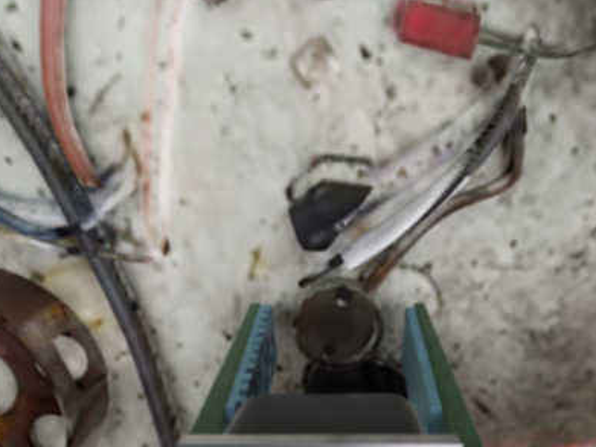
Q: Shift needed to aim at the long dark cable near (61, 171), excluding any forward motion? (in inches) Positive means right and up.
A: (-3.6, 2.1)
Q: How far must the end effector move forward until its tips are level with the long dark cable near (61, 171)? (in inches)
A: 0.7
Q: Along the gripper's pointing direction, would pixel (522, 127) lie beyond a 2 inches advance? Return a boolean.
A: False
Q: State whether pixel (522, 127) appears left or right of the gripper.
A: right
